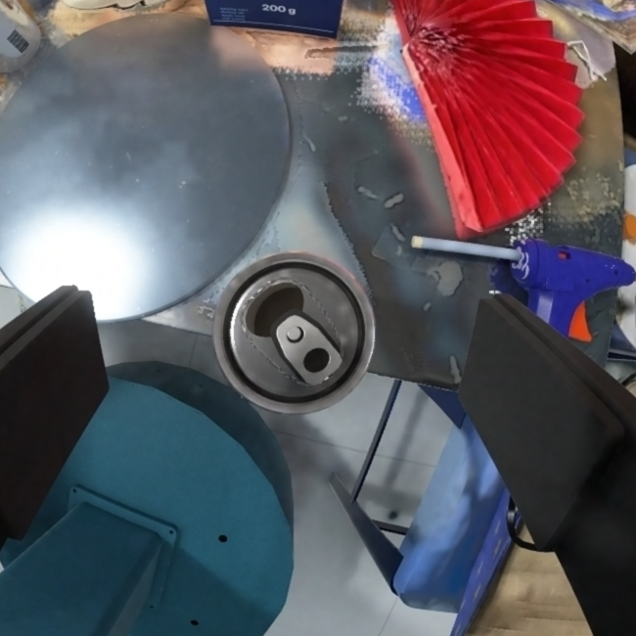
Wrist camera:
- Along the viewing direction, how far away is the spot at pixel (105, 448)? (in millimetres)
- 522 mm
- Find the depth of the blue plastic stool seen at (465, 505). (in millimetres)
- 400 mm
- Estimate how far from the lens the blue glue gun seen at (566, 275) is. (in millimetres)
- 240 mm
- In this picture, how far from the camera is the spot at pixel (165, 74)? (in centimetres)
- 25.1 cm
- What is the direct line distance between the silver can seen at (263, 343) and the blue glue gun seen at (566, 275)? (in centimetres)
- 21.4 cm
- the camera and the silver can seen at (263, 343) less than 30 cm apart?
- Yes
